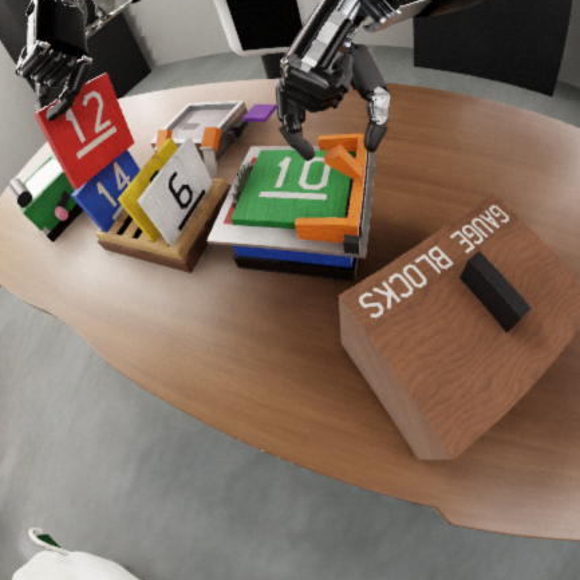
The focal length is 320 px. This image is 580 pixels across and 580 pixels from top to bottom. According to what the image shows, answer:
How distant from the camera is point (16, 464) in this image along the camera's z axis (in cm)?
99.4

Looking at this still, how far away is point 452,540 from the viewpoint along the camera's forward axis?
706mm

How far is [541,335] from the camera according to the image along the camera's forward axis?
0.19 m

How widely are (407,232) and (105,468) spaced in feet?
4.21

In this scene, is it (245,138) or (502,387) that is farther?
(245,138)

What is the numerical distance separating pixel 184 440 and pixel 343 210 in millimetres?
1017

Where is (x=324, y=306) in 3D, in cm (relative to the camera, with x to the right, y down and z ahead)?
(3.8, 1.7, 34.8)

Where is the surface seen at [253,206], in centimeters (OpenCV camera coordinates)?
(-3.6, -8.4, 31.8)

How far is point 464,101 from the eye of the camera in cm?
50.2

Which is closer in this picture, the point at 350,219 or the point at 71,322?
the point at 350,219

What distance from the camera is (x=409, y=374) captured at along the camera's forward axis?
0.651 ft

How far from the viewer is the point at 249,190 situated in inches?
13.02

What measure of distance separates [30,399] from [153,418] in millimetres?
771

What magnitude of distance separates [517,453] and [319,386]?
21.7 cm

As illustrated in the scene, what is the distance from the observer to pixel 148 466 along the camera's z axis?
0.97m

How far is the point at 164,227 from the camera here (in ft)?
1.17

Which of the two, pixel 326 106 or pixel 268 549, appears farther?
pixel 268 549
